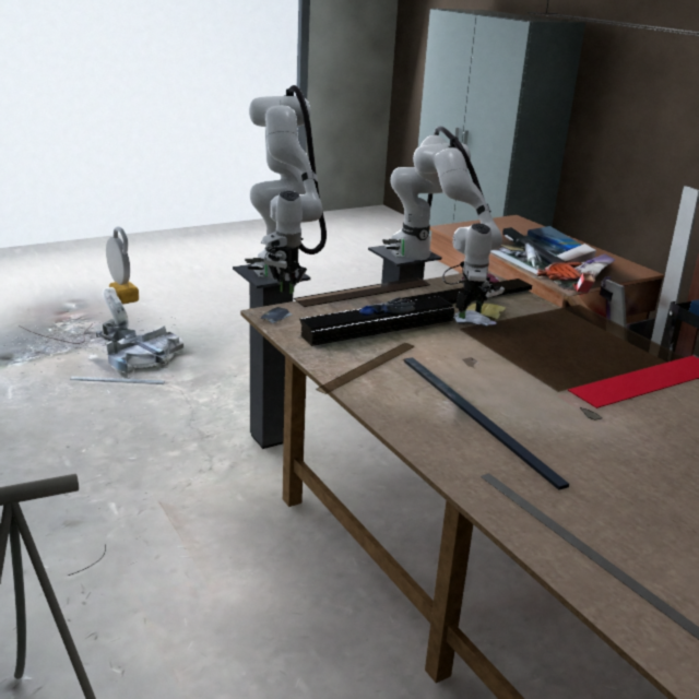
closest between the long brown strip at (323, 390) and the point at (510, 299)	The long brown strip at (323, 390).
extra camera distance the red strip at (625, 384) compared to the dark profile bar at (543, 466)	1.6 feet.
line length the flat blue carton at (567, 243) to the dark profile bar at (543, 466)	7.6 feet.
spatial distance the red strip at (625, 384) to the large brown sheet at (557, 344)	1.1 feet.
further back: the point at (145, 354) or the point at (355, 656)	The point at (145, 354).
